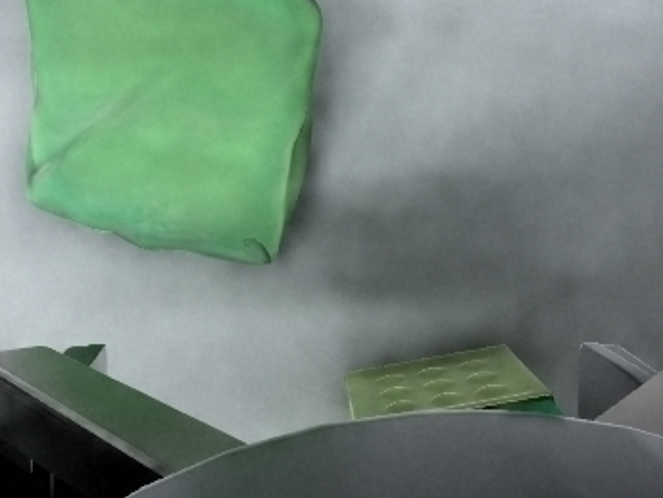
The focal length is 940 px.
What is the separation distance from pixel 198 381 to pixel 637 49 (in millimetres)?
177

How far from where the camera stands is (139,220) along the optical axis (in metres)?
0.287

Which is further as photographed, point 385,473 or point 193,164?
point 193,164

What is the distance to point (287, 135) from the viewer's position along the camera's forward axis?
25.5 cm

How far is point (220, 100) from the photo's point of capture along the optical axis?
24.7 cm

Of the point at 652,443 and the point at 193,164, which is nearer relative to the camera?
the point at 652,443

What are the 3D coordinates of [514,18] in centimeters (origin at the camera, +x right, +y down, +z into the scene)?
(5.8, -7.3, 29.6)

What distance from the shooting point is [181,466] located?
0.081 m

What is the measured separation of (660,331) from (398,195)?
0.317 feet

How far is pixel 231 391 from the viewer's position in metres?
0.311

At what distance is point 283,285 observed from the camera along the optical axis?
30.6 centimetres

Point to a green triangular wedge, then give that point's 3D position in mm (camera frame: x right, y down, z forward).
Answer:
(154, 68), at (-46, -47, 239)

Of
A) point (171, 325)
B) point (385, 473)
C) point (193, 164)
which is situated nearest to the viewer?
point (385, 473)

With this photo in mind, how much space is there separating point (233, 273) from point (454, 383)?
0.257ft

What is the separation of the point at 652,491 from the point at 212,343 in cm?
27.3

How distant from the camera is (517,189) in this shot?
0.304 m

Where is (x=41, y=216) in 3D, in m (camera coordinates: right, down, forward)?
(-0.094, -0.011, 0.300)

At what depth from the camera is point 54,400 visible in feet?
0.322
